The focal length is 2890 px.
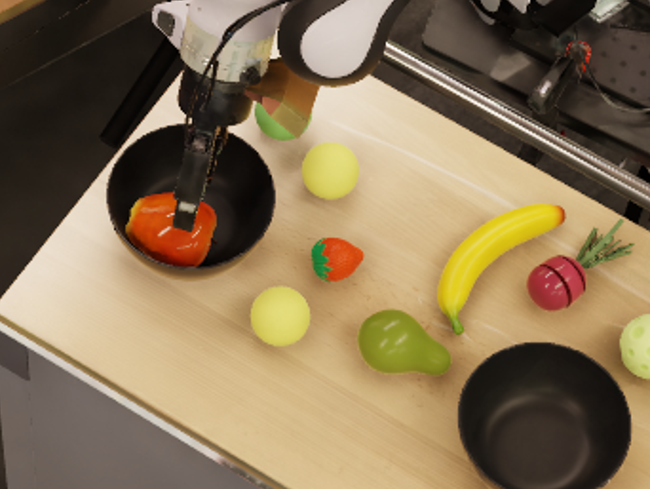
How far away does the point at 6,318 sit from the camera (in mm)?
2896

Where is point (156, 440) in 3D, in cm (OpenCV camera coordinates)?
(-16.9, 19.7, 290.5)

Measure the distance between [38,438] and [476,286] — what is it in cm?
51.0

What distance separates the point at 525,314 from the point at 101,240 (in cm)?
43.8

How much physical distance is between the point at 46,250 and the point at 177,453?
9.74 inches

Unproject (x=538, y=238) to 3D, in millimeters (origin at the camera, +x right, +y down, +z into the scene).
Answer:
(220, -6, 2974)

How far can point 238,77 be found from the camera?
2776 millimetres

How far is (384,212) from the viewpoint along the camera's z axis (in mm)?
2979

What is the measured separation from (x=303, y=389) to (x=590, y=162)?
0.415 metres

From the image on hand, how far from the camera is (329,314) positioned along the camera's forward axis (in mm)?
2918

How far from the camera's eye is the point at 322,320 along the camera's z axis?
2.914m

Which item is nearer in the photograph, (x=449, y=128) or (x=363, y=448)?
(x=363, y=448)

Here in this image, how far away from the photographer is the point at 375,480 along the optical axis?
283.2 cm

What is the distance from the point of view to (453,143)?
3023 mm

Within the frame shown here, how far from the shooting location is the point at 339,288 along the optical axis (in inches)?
115.47

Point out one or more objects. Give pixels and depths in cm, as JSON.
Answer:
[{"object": "red radish", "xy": [588, 259], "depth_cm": 293.2}, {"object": "yellow banana", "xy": [523, 223], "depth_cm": 294.0}, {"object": "black bowl", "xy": [555, 449], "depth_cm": 285.5}]

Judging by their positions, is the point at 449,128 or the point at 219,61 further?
the point at 449,128
